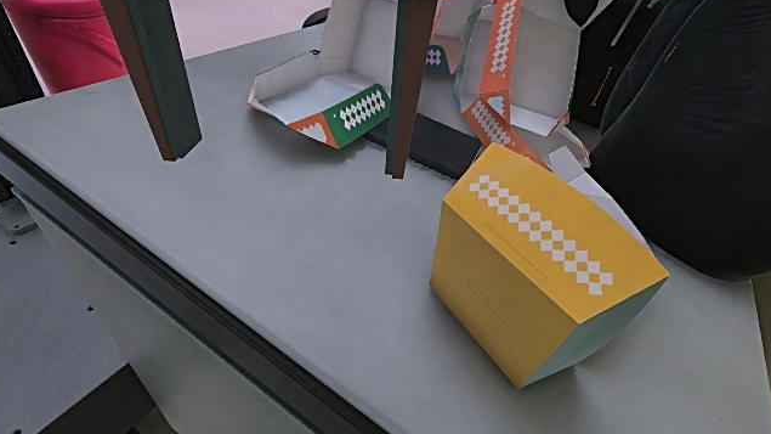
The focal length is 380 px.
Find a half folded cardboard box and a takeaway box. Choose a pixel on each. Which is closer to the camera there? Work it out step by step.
Half folded cardboard box: at (585, 260), depth ~ 16.8 cm
Takeaway box: at (532, 88), depth ~ 40.5 cm
Comparison: 16.8 < 40.5
Answer: half folded cardboard box
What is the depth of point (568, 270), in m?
0.167
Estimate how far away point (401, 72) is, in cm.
12.5
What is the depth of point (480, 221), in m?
0.187
